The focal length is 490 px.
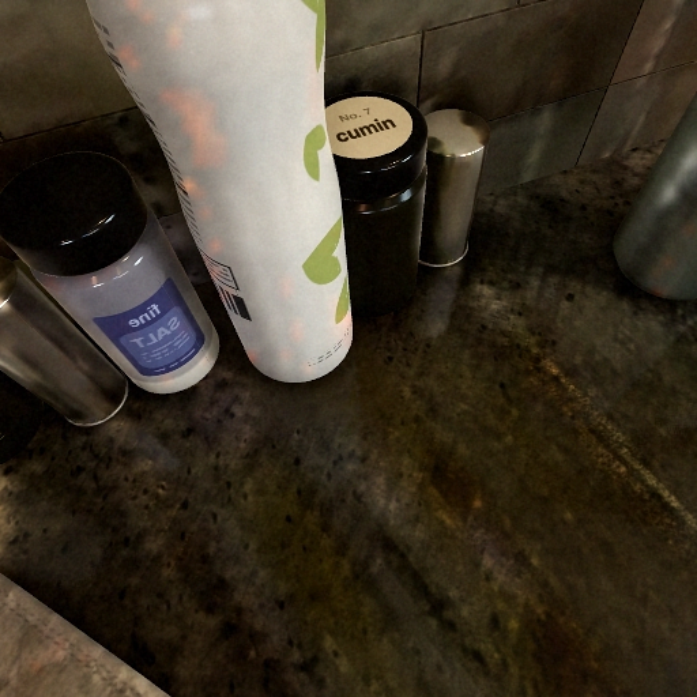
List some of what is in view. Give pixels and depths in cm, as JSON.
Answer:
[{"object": "jar", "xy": [140, 338], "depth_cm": 18.4}, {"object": "steel shaker", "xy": [82, 380], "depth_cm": 19.5}, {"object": "white spray bottle", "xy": [223, 104], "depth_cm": 10.5}]

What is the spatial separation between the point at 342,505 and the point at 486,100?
193 mm

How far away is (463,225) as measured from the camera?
232 millimetres

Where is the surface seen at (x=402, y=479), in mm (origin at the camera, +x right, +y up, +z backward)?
(22, -53, -198)

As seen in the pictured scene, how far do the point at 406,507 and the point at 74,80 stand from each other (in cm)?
19.2

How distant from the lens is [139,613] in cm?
17.8

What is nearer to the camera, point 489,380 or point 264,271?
point 264,271

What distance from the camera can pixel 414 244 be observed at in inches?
8.24

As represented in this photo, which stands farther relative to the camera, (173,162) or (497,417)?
(497,417)

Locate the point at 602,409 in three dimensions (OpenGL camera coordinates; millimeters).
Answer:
(109, -26, -209)

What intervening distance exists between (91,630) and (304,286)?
0.15m

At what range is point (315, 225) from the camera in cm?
14.6

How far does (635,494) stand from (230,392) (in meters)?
0.17

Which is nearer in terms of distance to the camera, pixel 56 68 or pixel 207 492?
pixel 56 68

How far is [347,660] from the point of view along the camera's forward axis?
0.17m

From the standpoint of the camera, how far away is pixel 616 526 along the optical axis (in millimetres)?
184

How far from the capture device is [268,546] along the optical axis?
0.19m

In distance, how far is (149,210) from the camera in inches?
6.79
